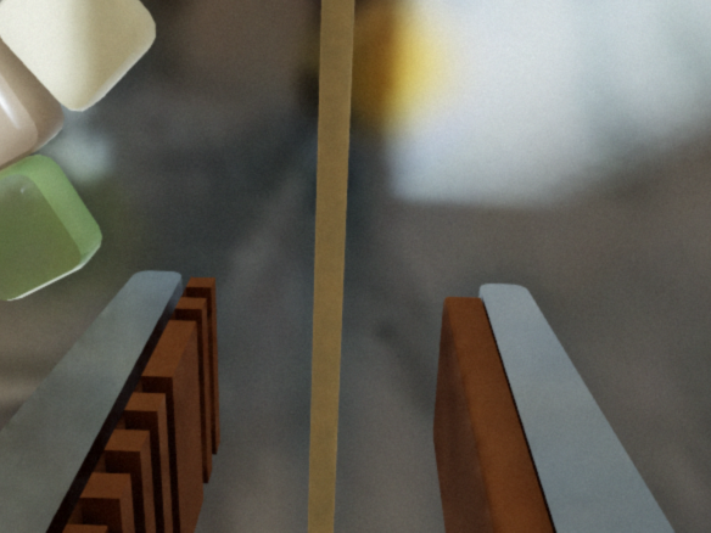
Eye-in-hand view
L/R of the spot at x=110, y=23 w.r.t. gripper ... Left.
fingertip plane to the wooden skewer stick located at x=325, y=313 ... 1.0 cm.
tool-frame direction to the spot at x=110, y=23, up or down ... Up.
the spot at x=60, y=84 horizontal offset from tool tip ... 2.3 cm to the left.
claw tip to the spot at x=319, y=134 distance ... 2.1 cm.
